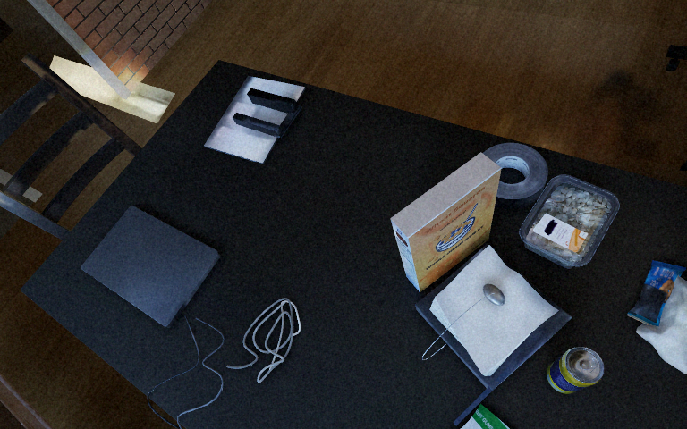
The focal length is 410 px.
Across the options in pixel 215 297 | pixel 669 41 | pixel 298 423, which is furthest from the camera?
pixel 669 41

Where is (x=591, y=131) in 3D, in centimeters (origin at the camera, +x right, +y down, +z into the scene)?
(109.3, -36.4, 180.8)

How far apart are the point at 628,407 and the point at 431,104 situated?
1.639 m

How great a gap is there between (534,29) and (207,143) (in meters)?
1.851

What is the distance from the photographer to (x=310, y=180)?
110.7cm

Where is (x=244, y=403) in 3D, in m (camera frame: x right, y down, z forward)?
(-0.208, 0.399, 0.866)

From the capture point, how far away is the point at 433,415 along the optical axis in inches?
30.59

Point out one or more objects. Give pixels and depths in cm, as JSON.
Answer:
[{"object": "white board", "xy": [264, 117], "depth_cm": 125.3}, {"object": "closed laptop", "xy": [150, 272], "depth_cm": 106.0}, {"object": "wooden chair", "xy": [100, 162], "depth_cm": 140.5}, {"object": "orange cereal box", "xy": [440, 213], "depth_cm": 65.9}]

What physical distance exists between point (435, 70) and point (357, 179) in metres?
1.381

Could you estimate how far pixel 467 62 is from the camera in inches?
85.23

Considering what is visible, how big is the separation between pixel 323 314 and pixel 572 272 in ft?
1.743

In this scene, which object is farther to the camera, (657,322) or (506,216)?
(506,216)

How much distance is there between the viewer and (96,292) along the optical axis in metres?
1.089

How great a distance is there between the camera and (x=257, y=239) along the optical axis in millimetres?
1056

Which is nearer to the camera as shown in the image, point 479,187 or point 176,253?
point 479,187

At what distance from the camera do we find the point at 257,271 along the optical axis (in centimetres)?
101.1

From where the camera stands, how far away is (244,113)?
1280mm

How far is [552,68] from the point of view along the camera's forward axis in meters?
2.019
